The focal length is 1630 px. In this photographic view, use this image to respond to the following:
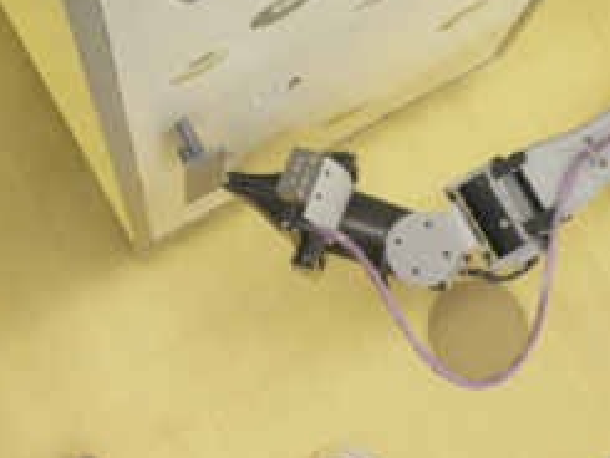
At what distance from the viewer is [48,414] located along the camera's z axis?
160.5 centimetres

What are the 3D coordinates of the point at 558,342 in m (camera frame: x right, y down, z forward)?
(0.254, 0.113, 1.646)

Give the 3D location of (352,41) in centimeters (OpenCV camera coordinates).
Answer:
(3.3, -13.1, 113.2)

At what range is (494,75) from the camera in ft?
5.526

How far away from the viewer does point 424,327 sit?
1.640 meters

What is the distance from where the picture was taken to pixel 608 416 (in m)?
1.638

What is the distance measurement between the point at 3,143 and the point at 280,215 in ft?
1.412

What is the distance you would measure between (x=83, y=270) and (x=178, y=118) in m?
0.588

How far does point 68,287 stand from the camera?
5.330ft

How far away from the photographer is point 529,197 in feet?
4.311

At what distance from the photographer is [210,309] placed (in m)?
1.630

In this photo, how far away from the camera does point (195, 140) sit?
1074mm

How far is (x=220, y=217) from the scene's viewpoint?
5.396ft

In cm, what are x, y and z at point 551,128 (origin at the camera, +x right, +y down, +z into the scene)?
(25.3, -10.4, 168.0)
